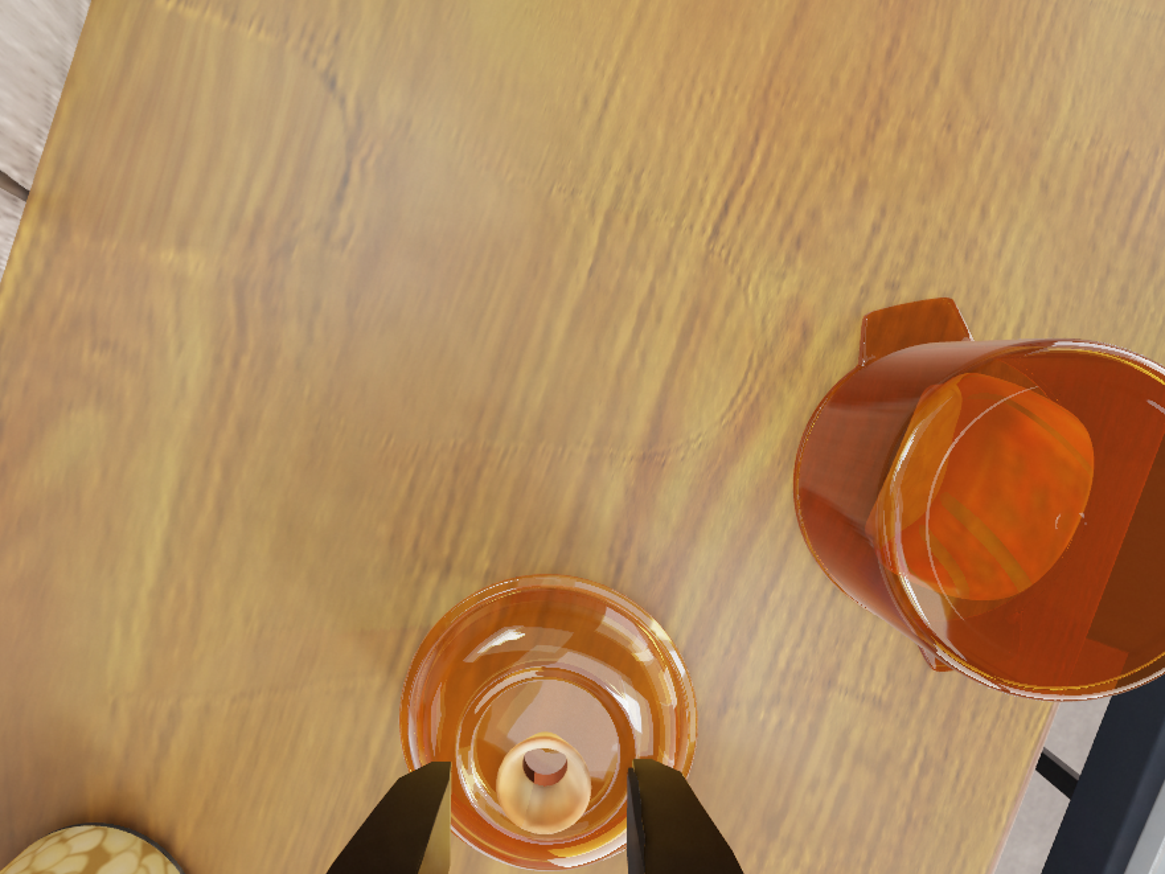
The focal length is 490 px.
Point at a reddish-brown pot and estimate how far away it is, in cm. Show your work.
Location: (913, 508)
Edge pixels: (971, 679), (1070, 338)
Apparent span = sqrt((1070 - 971)^2 + (679 - 338)^2) = 355 px
Actual span ≈ 7.7 cm
Depth = focal length * actual span / apparent span = 490 * 7.7 / 355 = 10.6 cm
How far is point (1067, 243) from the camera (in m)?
0.142
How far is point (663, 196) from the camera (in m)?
0.144
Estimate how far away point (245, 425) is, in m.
0.147
